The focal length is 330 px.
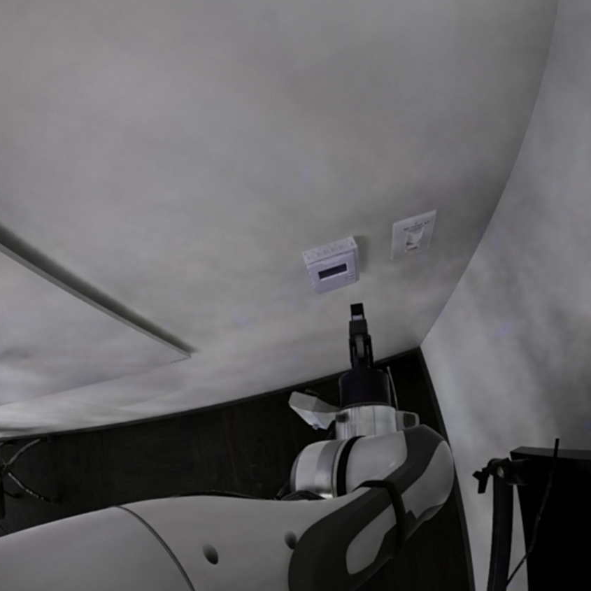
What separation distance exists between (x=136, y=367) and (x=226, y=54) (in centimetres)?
72.2

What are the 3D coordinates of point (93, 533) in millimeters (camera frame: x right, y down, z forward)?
(-90, 113, 108)

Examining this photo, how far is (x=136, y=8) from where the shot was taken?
0.509 ft

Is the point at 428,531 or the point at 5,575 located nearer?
the point at 5,575

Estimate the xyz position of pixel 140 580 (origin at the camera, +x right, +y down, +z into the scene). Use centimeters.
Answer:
(-6.1, 12.4, 9.5)

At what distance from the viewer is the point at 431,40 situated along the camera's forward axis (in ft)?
0.766

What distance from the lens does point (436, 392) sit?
1.303m

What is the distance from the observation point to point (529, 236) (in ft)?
1.491

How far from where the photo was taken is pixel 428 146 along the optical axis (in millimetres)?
365

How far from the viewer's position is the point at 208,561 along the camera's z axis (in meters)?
0.124

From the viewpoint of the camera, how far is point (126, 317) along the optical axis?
0.545 m

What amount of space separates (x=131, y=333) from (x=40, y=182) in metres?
0.365

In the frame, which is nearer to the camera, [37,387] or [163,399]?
[37,387]

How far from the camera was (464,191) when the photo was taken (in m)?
0.465

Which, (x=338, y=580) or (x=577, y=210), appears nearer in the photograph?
(x=338, y=580)

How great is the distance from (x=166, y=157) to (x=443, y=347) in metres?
1.079

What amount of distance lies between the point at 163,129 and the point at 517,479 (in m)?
0.482
